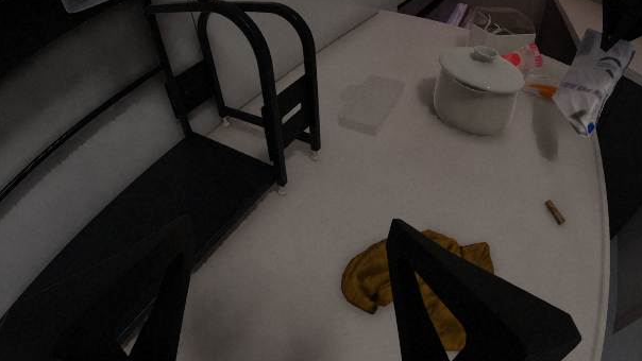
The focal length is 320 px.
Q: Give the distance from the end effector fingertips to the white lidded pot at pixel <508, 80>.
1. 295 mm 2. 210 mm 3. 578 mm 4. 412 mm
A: 4. 412 mm
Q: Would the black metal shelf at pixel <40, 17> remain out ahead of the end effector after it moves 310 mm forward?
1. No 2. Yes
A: 1. No
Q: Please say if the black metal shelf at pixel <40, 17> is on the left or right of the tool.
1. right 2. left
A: 2. left
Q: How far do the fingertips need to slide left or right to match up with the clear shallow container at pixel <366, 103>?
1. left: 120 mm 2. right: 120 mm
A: 2. right: 120 mm
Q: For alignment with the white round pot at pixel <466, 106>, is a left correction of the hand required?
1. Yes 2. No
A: 2. No
